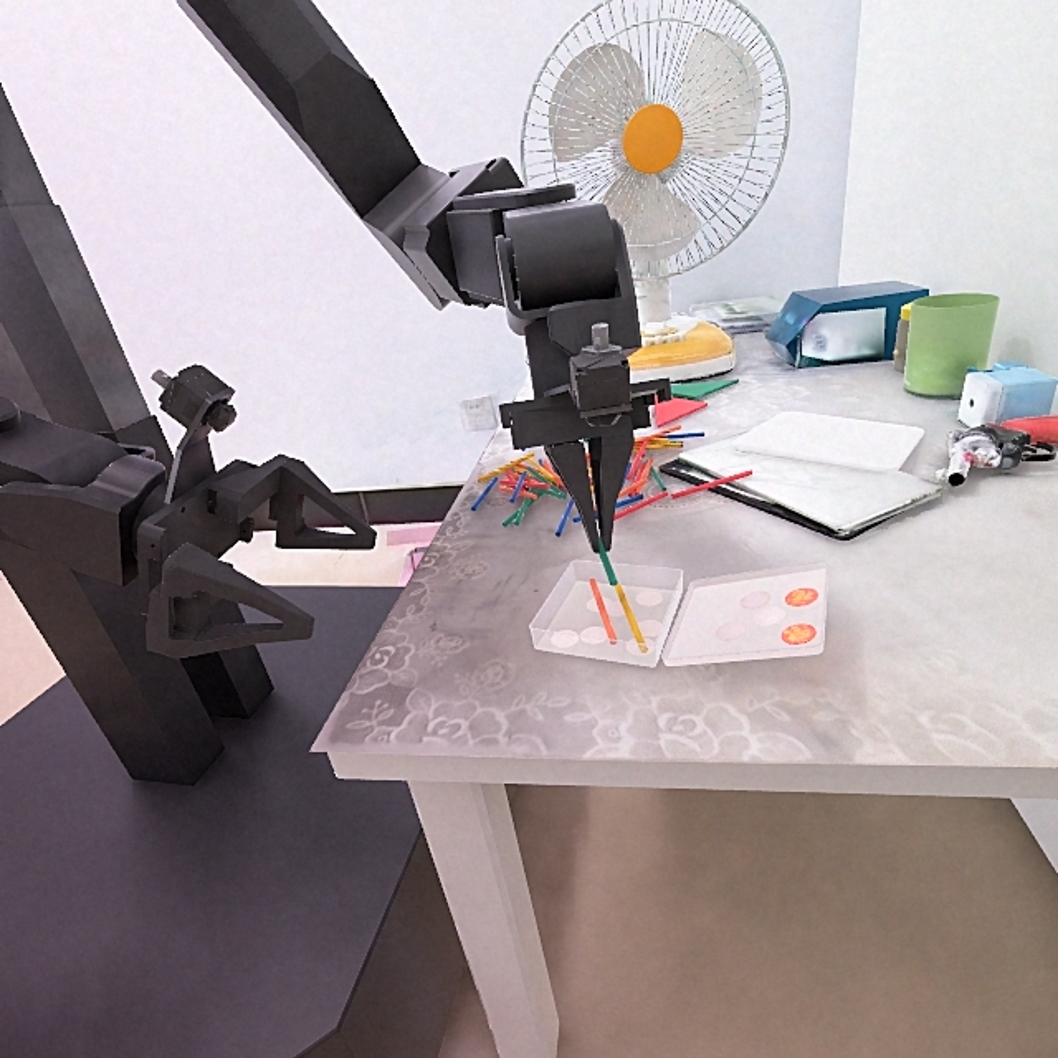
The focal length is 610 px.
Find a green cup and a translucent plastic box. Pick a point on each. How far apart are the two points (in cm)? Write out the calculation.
Green cup: pixel (931, 359), depth ~ 67.8 cm
Translucent plastic box: pixel (710, 633), depth ~ 36.7 cm
Difference across the image ~ 42.3 cm
Depth difference = 67.8 - 36.7 = 31.1 cm
Distance = sqrt(difference across the image**2 + depth difference**2) = sqrt(42.3**2 + 31.1**2) = 52.5 cm
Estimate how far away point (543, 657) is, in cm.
39.1
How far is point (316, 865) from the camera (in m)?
0.527
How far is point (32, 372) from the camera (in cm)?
54.1
